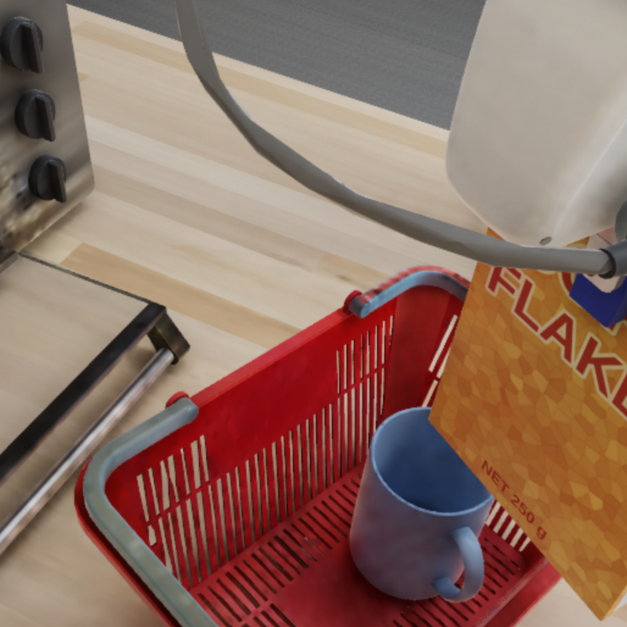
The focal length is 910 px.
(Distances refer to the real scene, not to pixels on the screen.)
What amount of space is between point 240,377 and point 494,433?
16.2cm

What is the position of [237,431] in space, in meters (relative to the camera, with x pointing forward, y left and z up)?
(0.532, 0.044, -0.068)

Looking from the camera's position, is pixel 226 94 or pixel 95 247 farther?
pixel 95 247

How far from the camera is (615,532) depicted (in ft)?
1.194

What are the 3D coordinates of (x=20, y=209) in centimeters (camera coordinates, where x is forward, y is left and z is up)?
(73.6, 23.6, 8.4)

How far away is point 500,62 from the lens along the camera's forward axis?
224 mm

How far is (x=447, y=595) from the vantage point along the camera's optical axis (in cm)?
53.8

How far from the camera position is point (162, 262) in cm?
78.4

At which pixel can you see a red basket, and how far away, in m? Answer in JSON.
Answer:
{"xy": [253, 404], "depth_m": 0.532}

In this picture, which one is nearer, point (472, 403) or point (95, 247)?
point (472, 403)

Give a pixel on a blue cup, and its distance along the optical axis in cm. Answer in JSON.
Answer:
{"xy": [426, 482], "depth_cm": 60.8}

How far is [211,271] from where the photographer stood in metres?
0.783

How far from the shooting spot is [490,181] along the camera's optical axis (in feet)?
0.774

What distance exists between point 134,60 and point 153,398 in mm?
495

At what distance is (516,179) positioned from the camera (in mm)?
228

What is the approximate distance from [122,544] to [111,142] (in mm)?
567

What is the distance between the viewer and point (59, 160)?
74.5cm

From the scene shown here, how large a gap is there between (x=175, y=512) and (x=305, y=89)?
0.617 m
